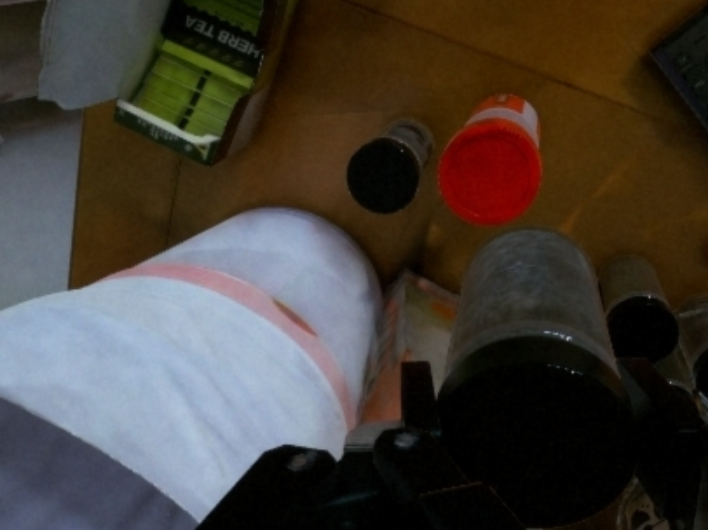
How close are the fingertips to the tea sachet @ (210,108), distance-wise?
about 36.0 centimetres
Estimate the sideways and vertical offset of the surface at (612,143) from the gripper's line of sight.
right 12.0 centimetres, up 3.1 centimetres
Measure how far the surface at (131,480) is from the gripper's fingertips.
about 36.6 centimetres
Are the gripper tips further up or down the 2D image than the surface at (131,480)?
up
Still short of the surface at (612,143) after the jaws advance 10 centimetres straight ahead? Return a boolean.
true
